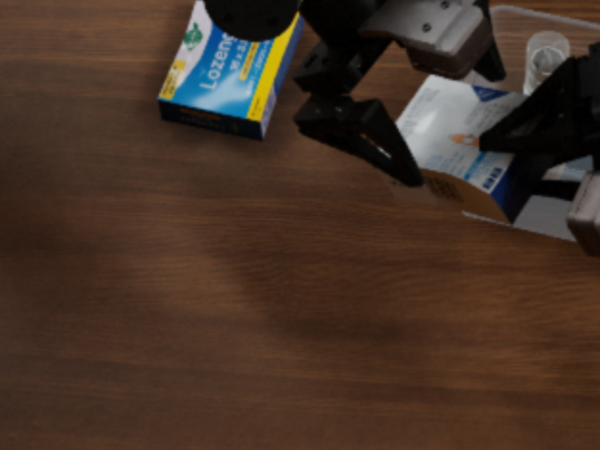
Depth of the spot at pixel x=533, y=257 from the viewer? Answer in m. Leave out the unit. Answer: 1.77
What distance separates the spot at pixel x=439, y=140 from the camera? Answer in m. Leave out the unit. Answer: 1.63
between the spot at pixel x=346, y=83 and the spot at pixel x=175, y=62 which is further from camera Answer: spot at pixel x=175, y=62
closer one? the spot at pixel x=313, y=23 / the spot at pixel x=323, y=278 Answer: spot at pixel x=313, y=23
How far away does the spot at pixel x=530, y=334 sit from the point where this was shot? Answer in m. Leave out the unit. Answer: 1.73
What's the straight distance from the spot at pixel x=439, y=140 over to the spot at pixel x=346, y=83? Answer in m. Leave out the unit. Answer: 0.13
